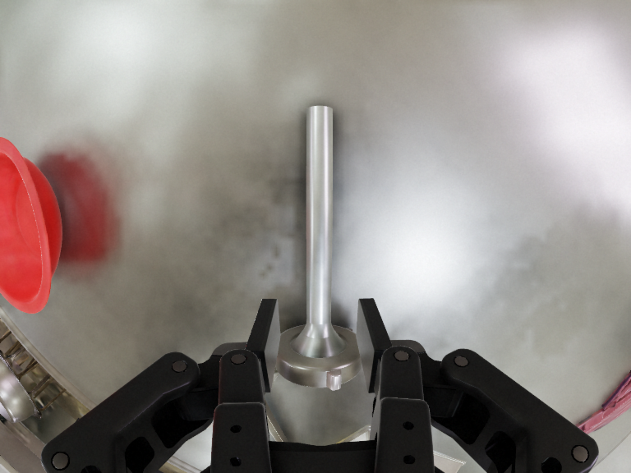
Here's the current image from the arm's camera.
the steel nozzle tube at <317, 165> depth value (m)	0.18
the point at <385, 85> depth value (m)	0.18
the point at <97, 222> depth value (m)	0.21
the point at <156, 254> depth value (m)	0.22
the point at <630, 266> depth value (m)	0.22
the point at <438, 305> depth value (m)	0.23
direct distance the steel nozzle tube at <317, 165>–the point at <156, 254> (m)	0.15
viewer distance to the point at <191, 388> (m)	0.07
